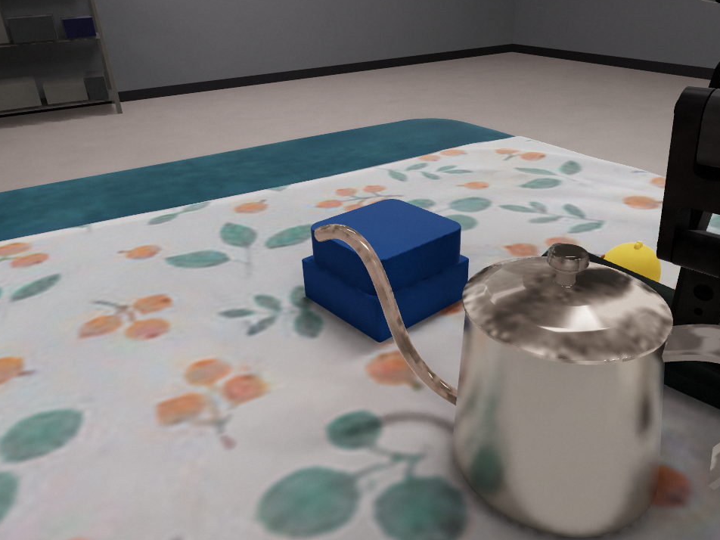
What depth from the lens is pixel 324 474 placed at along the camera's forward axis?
219mm

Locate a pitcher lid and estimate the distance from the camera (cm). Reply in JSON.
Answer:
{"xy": [550, 323], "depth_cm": 16.9}

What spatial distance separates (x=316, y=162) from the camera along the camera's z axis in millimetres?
583

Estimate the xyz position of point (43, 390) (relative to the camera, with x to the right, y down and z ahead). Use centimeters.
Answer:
(-15.1, 5.8, 27.1)

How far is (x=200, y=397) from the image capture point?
10.29 inches

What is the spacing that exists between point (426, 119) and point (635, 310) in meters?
0.59

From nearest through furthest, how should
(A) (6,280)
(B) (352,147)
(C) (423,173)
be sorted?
(A) (6,280) → (C) (423,173) → (B) (352,147)

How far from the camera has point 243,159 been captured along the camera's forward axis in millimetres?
602

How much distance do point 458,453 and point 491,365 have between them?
52mm

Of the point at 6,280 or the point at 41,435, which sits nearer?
the point at 41,435

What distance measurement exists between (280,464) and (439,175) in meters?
0.35

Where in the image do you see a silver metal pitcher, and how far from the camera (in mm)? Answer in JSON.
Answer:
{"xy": [541, 411], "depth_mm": 172}

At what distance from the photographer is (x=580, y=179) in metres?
0.49

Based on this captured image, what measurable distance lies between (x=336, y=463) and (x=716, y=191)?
161 millimetres

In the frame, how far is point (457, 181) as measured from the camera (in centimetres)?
50.3

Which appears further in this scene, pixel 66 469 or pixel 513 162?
pixel 513 162

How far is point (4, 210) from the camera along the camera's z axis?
49.9cm

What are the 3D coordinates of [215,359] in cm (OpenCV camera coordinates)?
(-7.3, 4.5, 28.7)

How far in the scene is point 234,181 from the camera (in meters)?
0.54
